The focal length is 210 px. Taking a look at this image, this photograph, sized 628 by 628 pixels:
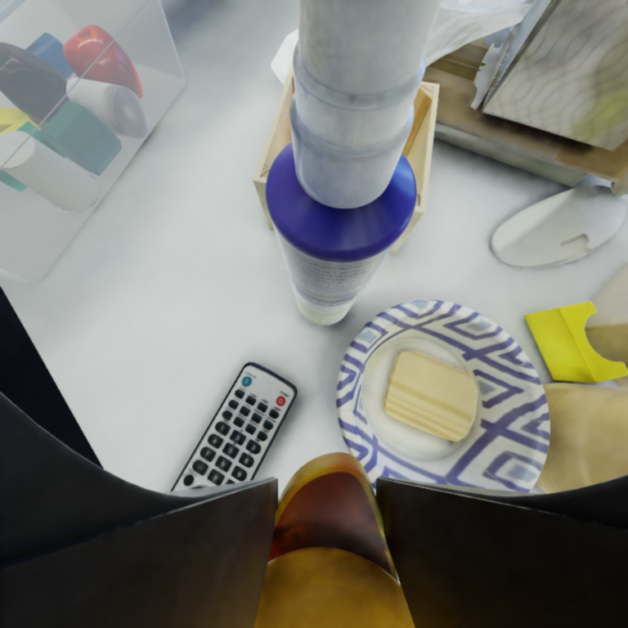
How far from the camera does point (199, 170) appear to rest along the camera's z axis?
234 mm

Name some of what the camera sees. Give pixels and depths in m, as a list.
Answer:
- spray bottle (324, 289): 0.096 m
- remote control (240, 437): 0.156 m
- wooden block (446, 392): 0.172 m
- yellow block (567, 336): 0.167 m

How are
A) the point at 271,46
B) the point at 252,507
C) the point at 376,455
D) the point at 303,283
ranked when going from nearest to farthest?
the point at 252,507 < the point at 303,283 < the point at 376,455 < the point at 271,46

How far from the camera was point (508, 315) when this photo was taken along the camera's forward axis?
0.199 meters

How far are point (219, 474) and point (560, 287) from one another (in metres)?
0.346

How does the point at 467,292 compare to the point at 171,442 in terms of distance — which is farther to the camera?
the point at 467,292

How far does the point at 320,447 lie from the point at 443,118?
0.322m

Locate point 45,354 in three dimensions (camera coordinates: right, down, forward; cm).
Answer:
(-24.5, 3.7, 19.0)

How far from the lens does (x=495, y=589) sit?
1.19 inches

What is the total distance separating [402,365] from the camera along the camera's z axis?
0.584ft

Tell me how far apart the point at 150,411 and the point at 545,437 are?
302mm

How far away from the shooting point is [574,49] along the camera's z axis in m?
0.138

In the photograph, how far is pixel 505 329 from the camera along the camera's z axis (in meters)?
0.196

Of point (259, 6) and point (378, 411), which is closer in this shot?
point (378, 411)

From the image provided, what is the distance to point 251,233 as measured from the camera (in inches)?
8.53

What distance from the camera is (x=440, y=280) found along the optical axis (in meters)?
0.206

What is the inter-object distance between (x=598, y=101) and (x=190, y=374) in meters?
0.383

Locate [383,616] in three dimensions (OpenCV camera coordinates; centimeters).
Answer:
(1.9, 8.3, 5.7)
